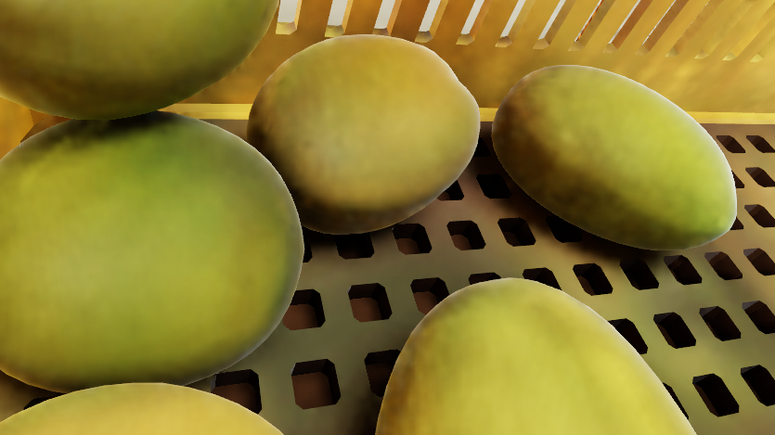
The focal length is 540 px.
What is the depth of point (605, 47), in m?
0.21
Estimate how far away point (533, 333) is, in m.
0.10
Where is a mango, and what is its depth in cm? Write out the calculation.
Pixel: (624, 158)
Endpoints: (502, 101), (735, 218)
Span in the image = sqrt((735 - 502)**2 + (218 - 101)**2) = 261 px
Physical span ~ 7.5 cm
Depth = focal length * physical span / span in the image = 540 * 7.5 / 261 = 15.5 cm
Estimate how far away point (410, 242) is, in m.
0.17
